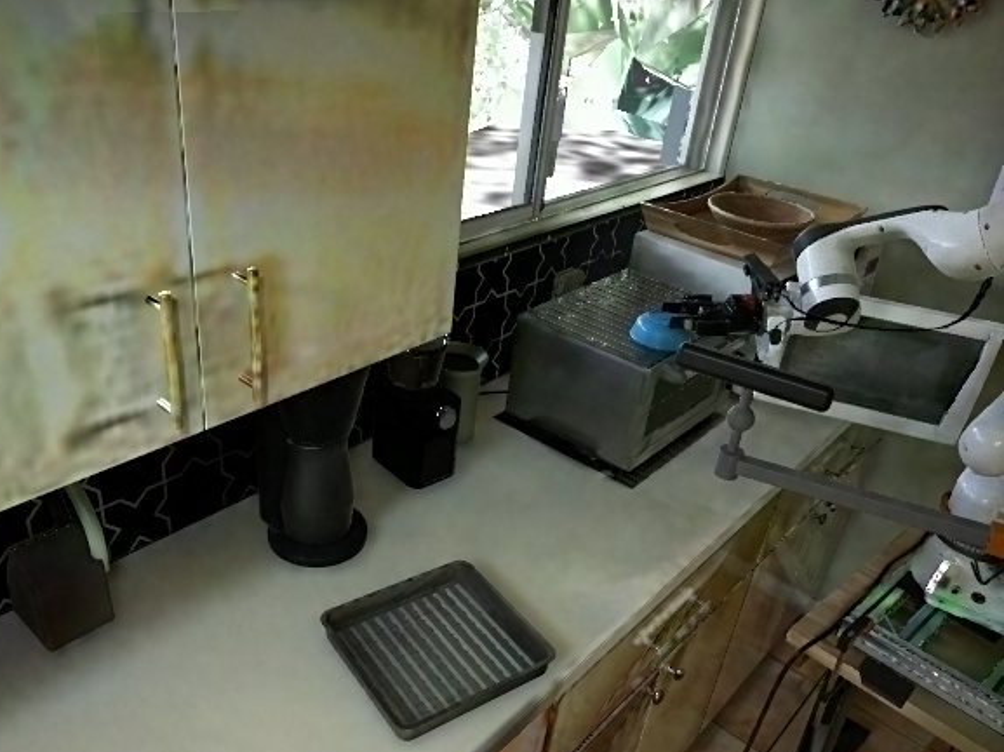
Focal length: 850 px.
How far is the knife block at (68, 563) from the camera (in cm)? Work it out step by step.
Real span: about 15.5 cm
Edges: (8, 588), (106, 549)
Span in pixels = sqrt((106 - 8)^2 + (588 - 549)^2) = 105 px
Depth = focal length * real span / span in pixels = 850 * 15.5 / 105 = 125.5 cm
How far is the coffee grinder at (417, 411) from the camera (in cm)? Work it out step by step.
Real span: about 16.7 cm
Edges: (374, 411), (460, 411)
Span in pixels = 460 - 374 = 86 px
Depth = focal length * real span / span in pixels = 850 * 16.7 / 86 = 165.1 cm
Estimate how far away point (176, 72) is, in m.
0.73
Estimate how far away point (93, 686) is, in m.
1.14
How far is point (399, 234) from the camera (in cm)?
101.1
